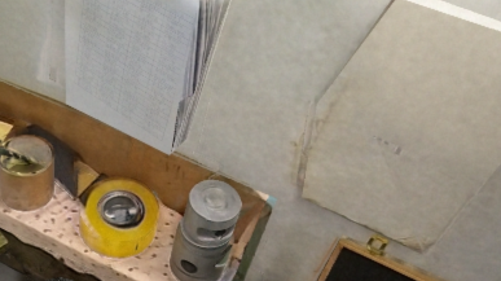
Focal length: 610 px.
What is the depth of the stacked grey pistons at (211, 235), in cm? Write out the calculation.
Actual span ≈ 9.2 cm
Opposite edges: (177, 227), (234, 241)
Span in the image = √((234 − 177)² + (241 − 227)²) = 59 px
Depth = focal length × actual span / span in the image = 610 × 9.2 / 59 = 95.1 cm
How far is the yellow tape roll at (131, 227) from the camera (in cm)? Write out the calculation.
Actual span ≈ 14.1 cm
Opposite edges: (119, 177), (119, 258)
Span in the image = 258 − 177 = 81 px
Depth = focal length × actual span / span in the image = 610 × 14.1 / 81 = 106.2 cm
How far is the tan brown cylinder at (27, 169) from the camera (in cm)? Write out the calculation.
Actual span ≈ 13.1 cm
Opposite edges: (21, 134), (34, 210)
Span in the image = √((34 − 21)² + (210 − 134)²) = 77 px
Depth = focal length × actual span / span in the image = 610 × 13.1 / 77 = 103.8 cm
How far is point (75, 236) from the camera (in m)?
1.015
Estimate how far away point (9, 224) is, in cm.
102.4
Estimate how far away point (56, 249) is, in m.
1.011
